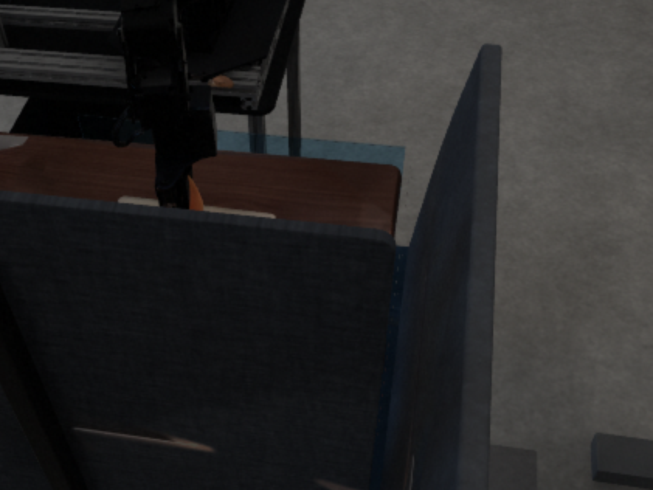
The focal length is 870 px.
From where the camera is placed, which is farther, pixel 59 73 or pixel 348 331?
pixel 59 73

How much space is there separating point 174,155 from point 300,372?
22.4 centimetres

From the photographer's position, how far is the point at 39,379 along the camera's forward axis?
1.947ft

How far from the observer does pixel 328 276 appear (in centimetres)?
47.4

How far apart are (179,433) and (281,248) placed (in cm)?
22.9

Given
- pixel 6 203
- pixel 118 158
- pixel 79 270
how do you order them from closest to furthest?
pixel 6 203, pixel 79 270, pixel 118 158

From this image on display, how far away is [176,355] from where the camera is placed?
55.2cm

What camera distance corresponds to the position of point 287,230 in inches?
17.82

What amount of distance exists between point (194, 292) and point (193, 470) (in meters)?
0.23

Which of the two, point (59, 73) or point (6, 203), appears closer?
point (6, 203)

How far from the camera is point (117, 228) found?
470mm

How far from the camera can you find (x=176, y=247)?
0.47m

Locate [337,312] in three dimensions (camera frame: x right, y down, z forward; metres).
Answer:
(0.006, 0.039, 0.496)

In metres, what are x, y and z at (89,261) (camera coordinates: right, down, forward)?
(-0.137, 0.009, 0.494)

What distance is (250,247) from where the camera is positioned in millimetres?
466

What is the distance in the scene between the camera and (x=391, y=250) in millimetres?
452

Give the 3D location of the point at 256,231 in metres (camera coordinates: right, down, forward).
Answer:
(-0.037, -0.007, 0.456)

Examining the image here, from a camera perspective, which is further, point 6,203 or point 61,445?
point 61,445

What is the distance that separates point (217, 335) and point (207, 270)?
0.199 ft

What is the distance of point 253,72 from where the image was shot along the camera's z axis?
1.05 m

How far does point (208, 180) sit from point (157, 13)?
1.140ft

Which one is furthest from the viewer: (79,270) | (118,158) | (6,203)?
(118,158)

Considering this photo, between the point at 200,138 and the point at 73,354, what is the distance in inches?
7.76
